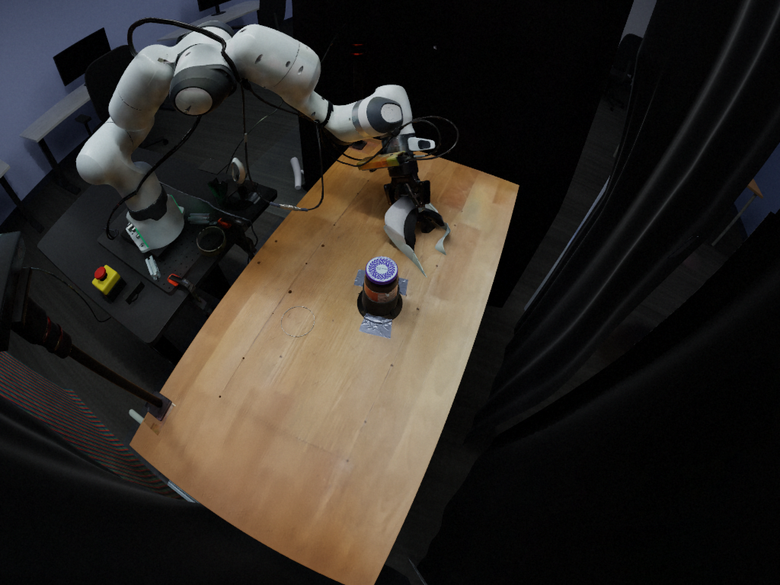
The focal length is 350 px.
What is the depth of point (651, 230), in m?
0.479
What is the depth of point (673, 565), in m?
0.191
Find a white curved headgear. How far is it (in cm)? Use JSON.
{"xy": [396, 224], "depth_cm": 87.5}
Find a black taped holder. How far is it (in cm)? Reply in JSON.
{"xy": [394, 306], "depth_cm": 78.9}
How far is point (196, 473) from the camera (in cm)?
58.3
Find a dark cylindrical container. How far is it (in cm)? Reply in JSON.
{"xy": [377, 294], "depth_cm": 72.7}
